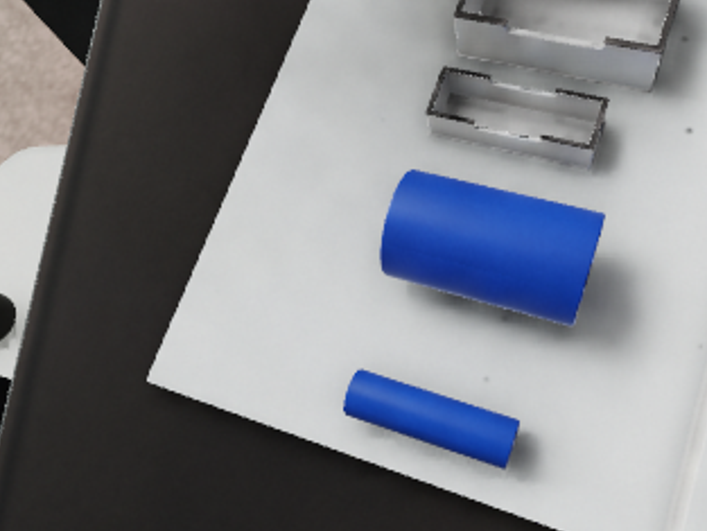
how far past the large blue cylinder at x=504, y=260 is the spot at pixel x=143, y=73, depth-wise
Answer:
99 mm
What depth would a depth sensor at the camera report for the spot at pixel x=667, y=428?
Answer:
192 mm
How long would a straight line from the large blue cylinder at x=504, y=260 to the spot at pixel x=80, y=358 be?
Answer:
153 mm
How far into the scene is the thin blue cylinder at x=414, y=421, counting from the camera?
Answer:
195 mm
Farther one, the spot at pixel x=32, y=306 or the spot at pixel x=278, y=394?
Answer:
the spot at pixel x=32, y=306
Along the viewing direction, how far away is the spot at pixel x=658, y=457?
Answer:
190 mm
